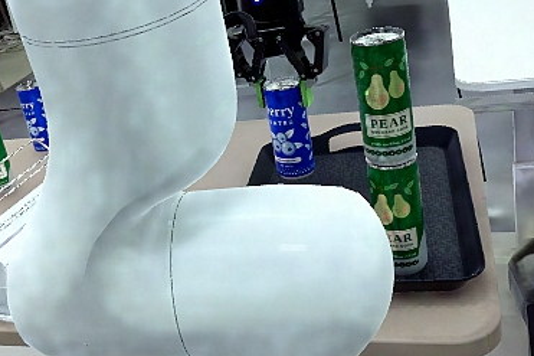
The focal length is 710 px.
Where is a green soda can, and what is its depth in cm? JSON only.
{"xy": [392, 110], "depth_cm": 70.1}
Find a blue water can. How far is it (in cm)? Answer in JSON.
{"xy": [298, 139], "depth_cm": 94.5}
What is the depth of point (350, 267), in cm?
40.7
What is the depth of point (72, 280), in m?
0.427
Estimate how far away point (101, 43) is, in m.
0.343
